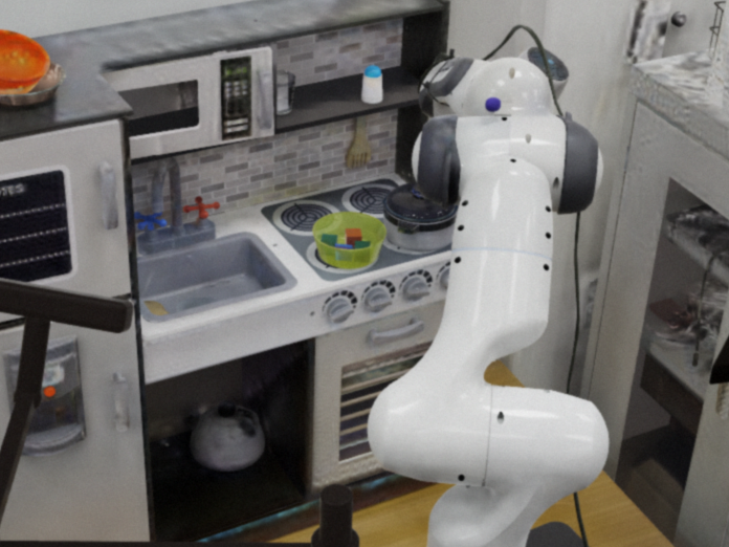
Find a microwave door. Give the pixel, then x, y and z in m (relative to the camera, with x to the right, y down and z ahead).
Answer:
[218,93], at (-0.220, -0.271, 2.158)

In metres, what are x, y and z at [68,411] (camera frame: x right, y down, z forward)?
(-0.448, 0.209, 2.176)

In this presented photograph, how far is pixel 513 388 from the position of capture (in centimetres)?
152.9

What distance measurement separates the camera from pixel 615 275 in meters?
2.717

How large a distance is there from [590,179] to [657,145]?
0.942 m

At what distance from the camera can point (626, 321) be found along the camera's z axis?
8.915 ft

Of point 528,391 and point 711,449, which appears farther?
point 711,449

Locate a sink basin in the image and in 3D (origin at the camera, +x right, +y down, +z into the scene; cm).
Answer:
[214, 264], at (-24.8, -1.5, 236.5)

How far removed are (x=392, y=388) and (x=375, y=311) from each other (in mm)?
815

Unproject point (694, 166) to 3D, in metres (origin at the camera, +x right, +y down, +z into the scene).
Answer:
(0.562, -0.182, 2.431)

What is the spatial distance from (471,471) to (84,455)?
0.884m

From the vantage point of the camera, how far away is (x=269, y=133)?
2.232 metres

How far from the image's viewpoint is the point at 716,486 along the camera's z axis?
258.1cm

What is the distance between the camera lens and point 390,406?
1.506 meters

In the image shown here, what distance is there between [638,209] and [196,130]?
0.872 m

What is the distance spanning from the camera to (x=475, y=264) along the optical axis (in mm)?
1518

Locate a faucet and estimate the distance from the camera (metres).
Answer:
[168, 165], 2.225 metres

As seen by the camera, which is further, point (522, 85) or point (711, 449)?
point (711, 449)

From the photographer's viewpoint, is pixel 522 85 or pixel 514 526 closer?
pixel 514 526

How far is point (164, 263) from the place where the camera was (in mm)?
2318
